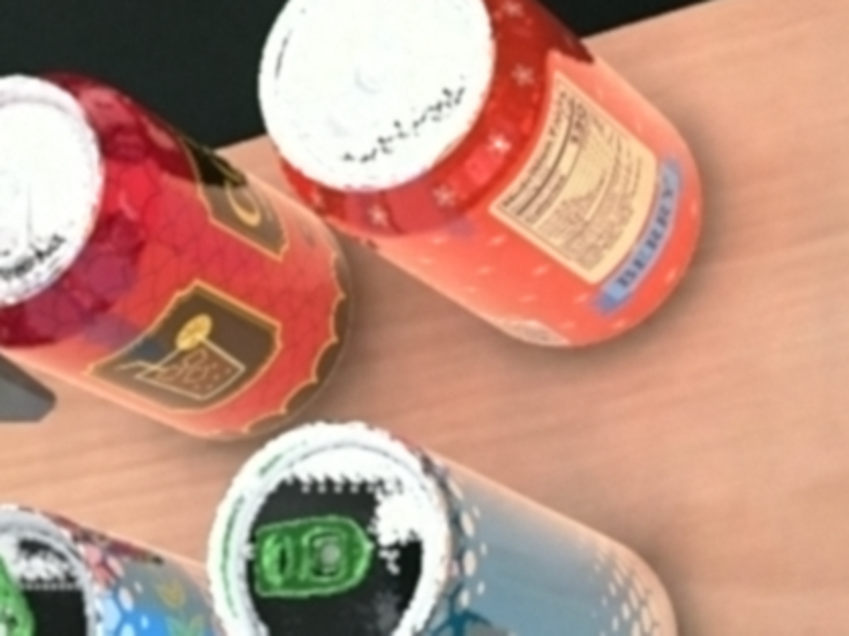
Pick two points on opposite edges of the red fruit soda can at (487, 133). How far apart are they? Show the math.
Real size ~ 6.3 cm
Edge pixels: (400, 266), (561, 24)
Size in the image = sqrt((561 - 400)**2 + (266 - 24)**2) = 291 px
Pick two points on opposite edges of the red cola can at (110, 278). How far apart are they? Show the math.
Real size ~ 6.4 cm
Edge pixels: (52, 374), (196, 140)
Size in the image = sqrt((196 - 52)**2 + (374 - 140)**2) = 275 px
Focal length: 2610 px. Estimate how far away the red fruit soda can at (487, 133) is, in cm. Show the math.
Distance from the camera = focal length * real size / size in the image = 2610 * 6.3 / 291 = 56.5 cm
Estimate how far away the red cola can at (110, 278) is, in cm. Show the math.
Distance from the camera = focal length * real size / size in the image = 2610 * 6.4 / 275 = 60.7 cm
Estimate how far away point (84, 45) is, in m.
0.797
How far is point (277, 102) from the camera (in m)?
0.562
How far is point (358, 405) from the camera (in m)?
0.667
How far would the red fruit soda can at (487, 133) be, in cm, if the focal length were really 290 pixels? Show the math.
Distance from the camera = focal length * real size / size in the image = 290 * 6.3 / 291 = 6.3 cm
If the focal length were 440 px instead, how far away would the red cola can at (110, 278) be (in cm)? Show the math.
Distance from the camera = focal length * real size / size in the image = 440 * 6.4 / 275 = 10.2 cm
